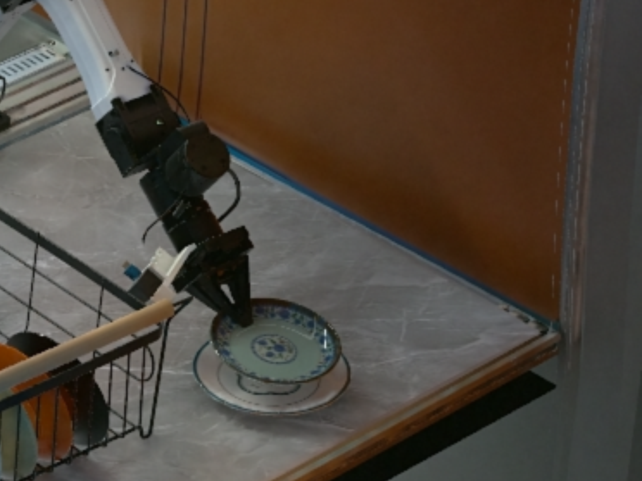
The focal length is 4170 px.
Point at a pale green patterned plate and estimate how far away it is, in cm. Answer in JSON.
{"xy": [273, 335], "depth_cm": 475.6}
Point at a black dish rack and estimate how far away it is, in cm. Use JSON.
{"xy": [144, 316], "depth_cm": 450.0}
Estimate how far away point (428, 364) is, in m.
4.796
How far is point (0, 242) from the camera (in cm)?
499.7
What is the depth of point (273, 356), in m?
4.728
